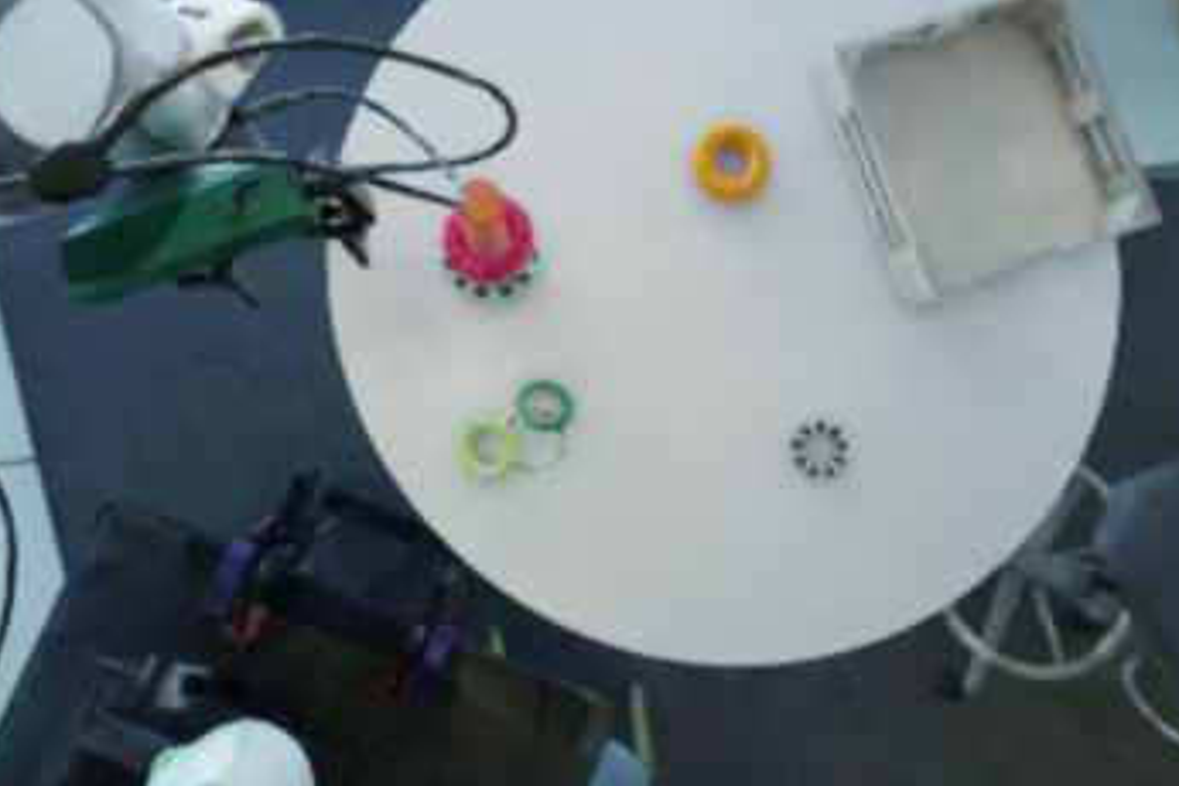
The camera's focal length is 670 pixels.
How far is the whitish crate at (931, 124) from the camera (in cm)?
72.8
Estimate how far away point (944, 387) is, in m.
0.77
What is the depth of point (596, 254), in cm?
76.5
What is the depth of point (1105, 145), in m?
0.77
